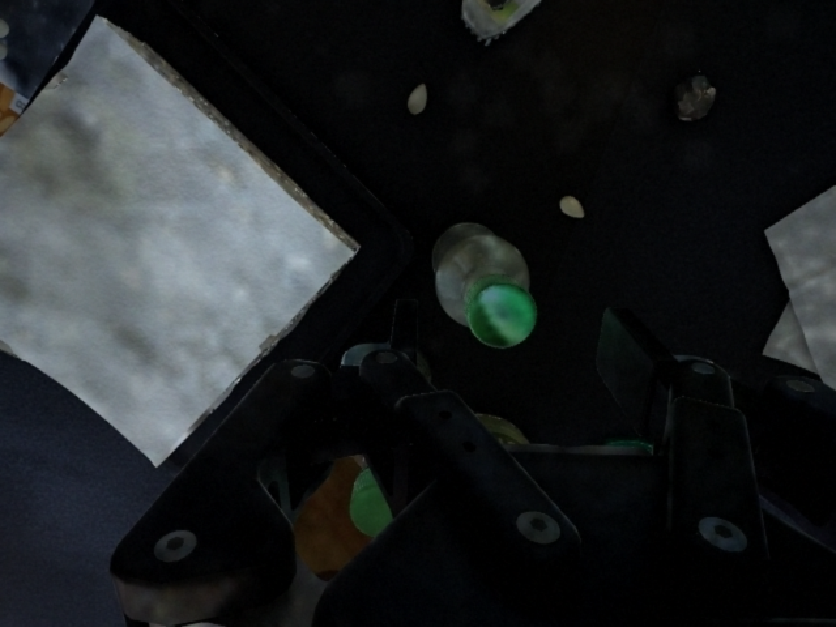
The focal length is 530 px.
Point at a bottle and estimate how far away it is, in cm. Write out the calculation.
Position in the image: (456, 260)
Endpoints: (436, 289), (511, 245)
Span in the image = √((511 − 436)² + (289 − 245)²) = 87 px
Real span ≈ 4.2 cm
Distance from the camera = focal length × real span / span in the image = 530 × 4.2 / 87 = 25.6 cm
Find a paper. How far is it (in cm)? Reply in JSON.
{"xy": [790, 344], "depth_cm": 36.8}
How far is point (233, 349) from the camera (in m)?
0.285
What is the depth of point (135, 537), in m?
0.073
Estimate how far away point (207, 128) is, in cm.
26.9
